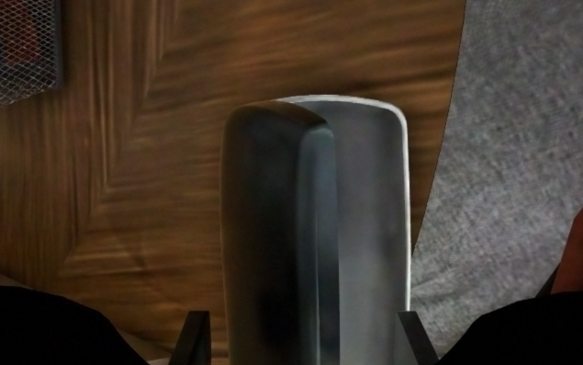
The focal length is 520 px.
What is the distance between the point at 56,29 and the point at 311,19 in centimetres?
12.2

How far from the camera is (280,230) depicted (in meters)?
0.15

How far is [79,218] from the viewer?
0.27 metres

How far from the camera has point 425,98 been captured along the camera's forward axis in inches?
7.48

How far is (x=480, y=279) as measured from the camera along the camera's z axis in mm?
654

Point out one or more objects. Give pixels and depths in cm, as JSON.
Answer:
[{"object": "mesh basket", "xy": [48, 28], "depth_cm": 24.2}]

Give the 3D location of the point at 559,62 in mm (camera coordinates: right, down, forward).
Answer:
(294, -131, 566)

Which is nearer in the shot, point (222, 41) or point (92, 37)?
point (222, 41)

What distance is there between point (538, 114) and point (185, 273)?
478 mm

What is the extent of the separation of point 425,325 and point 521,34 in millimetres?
397

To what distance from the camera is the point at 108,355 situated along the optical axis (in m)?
0.02

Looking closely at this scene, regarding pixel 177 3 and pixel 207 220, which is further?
pixel 207 220

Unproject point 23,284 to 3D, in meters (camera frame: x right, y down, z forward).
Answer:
(-0.156, 0.059, 0.300)

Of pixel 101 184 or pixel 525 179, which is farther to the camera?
pixel 525 179

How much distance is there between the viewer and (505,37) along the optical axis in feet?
1.93

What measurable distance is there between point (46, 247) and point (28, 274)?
0.03 metres

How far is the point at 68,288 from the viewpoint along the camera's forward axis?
11.29 inches

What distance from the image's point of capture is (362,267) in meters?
0.22
